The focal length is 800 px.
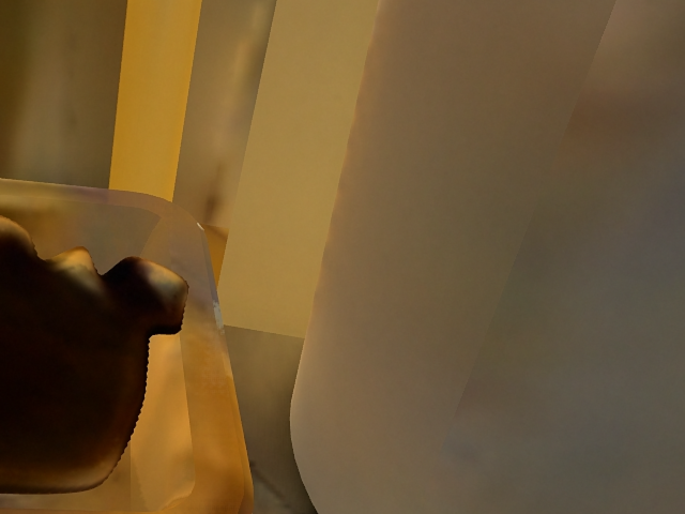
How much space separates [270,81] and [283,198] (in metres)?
0.031

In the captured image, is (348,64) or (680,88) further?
(348,64)

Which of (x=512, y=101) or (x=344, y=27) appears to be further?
(x=344, y=27)

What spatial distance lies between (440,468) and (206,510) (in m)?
0.036

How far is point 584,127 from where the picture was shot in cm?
9.2

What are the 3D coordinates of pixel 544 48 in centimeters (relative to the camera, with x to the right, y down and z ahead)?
(2.3, -2.4, 9.3)

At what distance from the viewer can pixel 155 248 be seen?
0.169m

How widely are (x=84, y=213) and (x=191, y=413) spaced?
0.213ft

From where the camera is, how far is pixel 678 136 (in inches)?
3.41

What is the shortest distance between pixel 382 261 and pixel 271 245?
0.097 meters

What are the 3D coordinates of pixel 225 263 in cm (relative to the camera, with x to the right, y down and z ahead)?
(-3.2, 0.2, 22.1)

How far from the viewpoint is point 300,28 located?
0.189m

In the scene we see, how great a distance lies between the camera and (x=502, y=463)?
0.115 meters

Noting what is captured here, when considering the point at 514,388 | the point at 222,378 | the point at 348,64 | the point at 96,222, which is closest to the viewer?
the point at 514,388

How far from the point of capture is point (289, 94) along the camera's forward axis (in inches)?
7.75

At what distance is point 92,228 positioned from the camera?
6.78 inches

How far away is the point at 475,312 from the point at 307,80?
102mm

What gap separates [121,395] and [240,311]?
0.107 metres

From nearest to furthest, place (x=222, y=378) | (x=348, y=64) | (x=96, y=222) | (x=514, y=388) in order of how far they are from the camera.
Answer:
(x=514, y=388) < (x=222, y=378) < (x=96, y=222) < (x=348, y=64)

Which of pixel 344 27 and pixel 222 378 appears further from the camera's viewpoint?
pixel 344 27

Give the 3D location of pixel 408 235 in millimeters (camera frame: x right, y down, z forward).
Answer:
(10, -3, 118)

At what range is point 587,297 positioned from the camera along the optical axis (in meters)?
0.099

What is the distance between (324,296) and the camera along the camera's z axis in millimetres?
148
